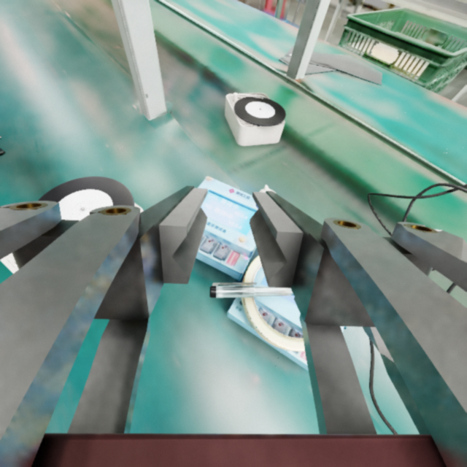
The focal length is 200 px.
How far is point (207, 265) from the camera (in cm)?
25.3
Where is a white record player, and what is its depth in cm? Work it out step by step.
Location: (253, 110)
Edges: (255, 92), (255, 145)
Apparent size = 145 - 92 = 53 px
Physical size ≈ 11.1 cm
Distance = focal length · physical size / apparent size = 200 · 11.1 / 53 = 41.9 cm
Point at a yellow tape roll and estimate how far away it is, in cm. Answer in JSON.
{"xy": [264, 326], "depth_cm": 16.7}
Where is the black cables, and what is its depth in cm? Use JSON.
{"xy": [405, 217], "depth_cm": 22.3}
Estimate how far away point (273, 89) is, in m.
0.56
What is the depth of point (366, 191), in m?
0.38
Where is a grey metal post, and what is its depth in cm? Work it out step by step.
Location: (147, 90)
Edges: (127, 61), (157, 52)
Apparent size = √((157 - 127)² + (61 - 52)²) = 31 px
Physical size ≈ 5.3 cm
Distance = focal length · physical size / apparent size = 200 · 5.3 / 31 = 34.2 cm
